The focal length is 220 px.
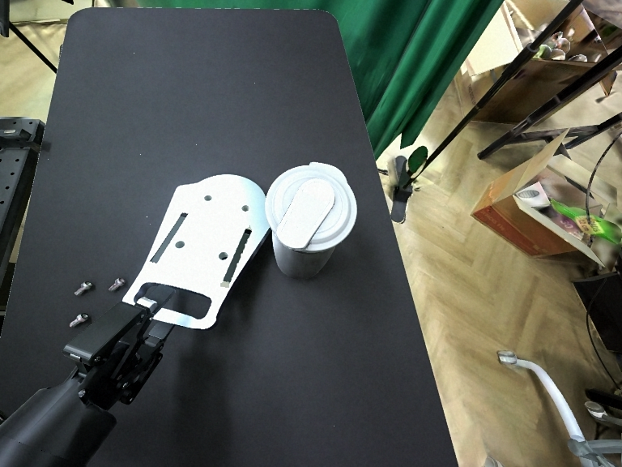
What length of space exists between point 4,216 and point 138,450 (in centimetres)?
46.5

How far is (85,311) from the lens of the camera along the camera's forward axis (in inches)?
14.56

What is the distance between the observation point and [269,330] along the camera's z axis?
38.7 centimetres

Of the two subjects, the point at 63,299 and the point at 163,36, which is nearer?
the point at 63,299

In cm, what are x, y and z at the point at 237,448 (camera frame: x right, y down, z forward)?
(-11.1, 32.6, 33.6)

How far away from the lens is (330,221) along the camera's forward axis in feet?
0.66

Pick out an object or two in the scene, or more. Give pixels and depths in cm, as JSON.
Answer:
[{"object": "metal mounting plate", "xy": [211, 230], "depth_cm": 37.5}]

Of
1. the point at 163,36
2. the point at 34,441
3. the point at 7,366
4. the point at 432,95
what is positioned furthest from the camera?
the point at 432,95

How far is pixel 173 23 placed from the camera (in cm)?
57.8

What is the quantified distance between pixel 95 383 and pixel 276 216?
229 mm

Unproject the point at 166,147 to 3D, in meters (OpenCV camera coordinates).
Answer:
(-0.307, -0.182, 0.471)

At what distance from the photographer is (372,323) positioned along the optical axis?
406 millimetres

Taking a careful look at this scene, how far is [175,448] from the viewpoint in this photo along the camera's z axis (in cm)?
32.9

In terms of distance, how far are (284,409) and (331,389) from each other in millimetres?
81

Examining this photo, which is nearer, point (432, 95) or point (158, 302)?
point (158, 302)

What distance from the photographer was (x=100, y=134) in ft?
1.53

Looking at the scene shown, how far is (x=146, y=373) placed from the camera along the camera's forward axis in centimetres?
28.6

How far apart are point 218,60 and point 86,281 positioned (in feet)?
1.85
